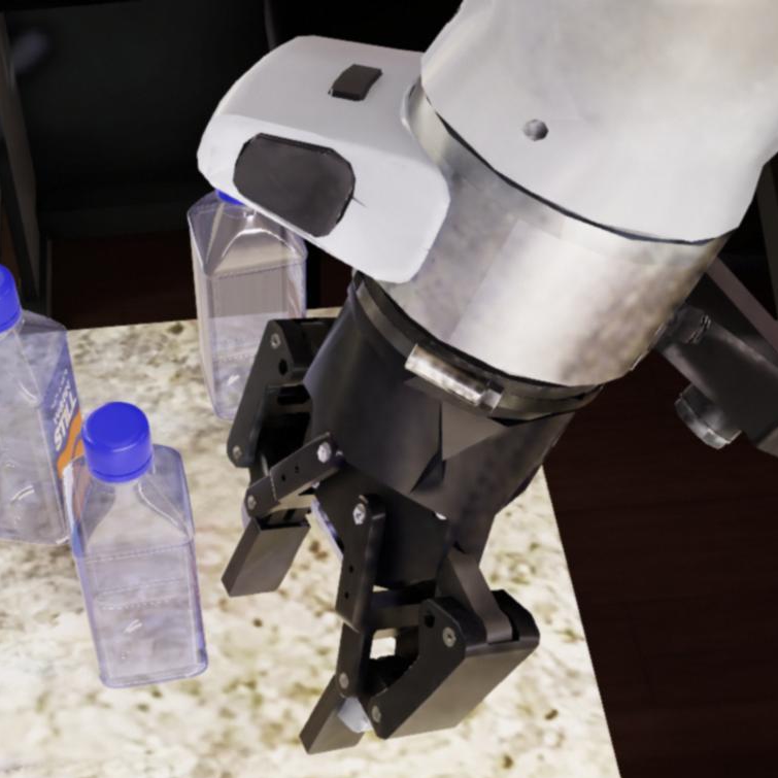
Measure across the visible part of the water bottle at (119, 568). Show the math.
Real size ≈ 5.7 cm
Endpoints: (77, 575), (195, 557)
Size in pixels = sqrt((195 - 77)^2 + (575 - 557)^2) = 119 px
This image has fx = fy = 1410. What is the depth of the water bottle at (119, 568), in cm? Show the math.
Depth = focal length * real size / size in pixels = 1410 * 5.7 / 119 = 67.5 cm
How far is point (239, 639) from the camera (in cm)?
77.8
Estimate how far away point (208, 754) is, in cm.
73.6
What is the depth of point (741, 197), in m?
0.334
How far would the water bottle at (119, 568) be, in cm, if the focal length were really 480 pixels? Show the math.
Depth = focal length * real size / size in pixels = 480 * 5.7 / 119 = 23.0 cm
